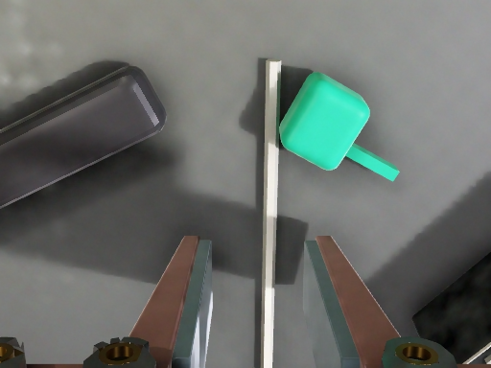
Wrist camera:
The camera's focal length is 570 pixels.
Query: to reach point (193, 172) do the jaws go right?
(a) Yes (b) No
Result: b
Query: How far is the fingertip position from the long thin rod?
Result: 1.0cm
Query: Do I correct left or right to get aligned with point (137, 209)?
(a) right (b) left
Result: b
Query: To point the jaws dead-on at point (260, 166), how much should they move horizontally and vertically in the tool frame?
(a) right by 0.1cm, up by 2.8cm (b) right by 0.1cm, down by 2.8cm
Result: a
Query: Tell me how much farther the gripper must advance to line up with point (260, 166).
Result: 0.6cm
